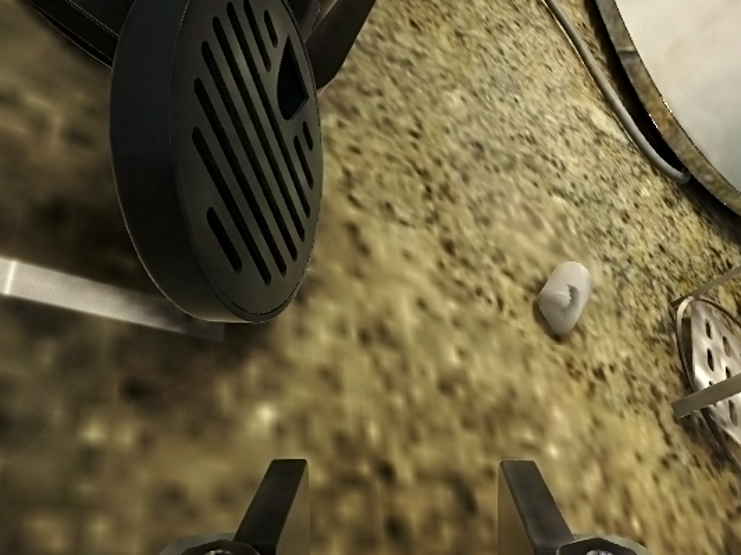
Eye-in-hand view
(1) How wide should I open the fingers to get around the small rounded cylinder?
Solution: about 20 mm
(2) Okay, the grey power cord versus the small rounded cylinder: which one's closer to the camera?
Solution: the small rounded cylinder
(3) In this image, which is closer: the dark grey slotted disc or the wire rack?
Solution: the dark grey slotted disc
